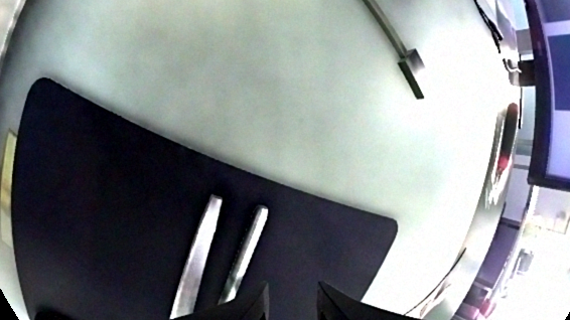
Which way and how far, horizontally and vertically, to line the fingers up with the spot at x=196, y=214? A rough figure will do. Reply in plain English.
The alignment correction needed for the spot at x=196, y=214 in the tool frame is 2in to the left and 1in up.
The metal tweezers at x=199, y=257 or the brush at x=410, y=63 — which is the hand nearer to? Reply in plain English.
Relative to the fingertips, the closer of the metal tweezers at x=199, y=257 and the brush at x=410, y=63 is the metal tweezers.
Give the up/down error between the gripper's forward axis and the spot at x=487, y=116, measured in the wrist camera view. A rough figure will do. Reply in plain English.
In the end effector frame, the vertical misalignment between the approach axis and the spot at x=487, y=116 is 4in up.
What's the lateral misalignment of the spot at x=487, y=116 relative to the jaws? A rough figure will do. Reply in plain English.
The lateral offset of the spot at x=487, y=116 from the gripper fingertips is 11in to the right.
